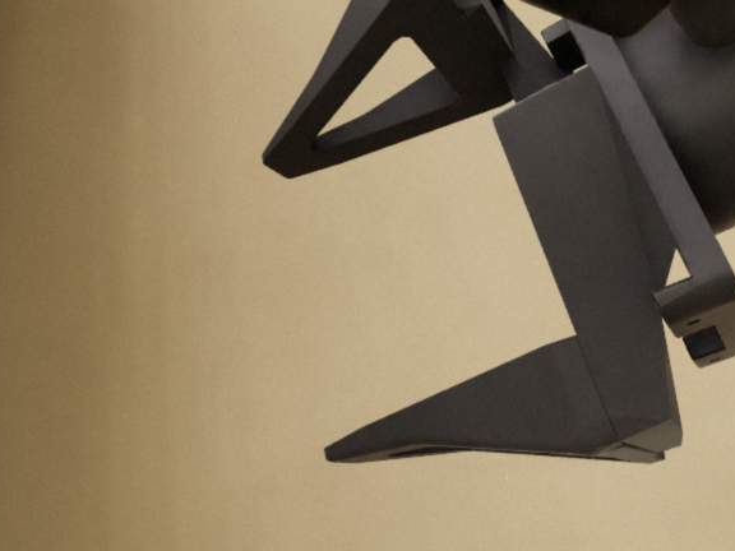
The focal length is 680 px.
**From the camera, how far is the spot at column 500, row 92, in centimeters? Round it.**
21 cm

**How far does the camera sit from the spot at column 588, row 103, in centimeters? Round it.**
13 cm

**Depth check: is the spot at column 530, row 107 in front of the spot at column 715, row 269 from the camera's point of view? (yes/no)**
No

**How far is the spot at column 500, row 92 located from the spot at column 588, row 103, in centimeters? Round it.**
8 cm

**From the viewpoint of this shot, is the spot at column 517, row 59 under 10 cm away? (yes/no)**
No

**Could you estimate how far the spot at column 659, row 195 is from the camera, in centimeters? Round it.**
12 cm

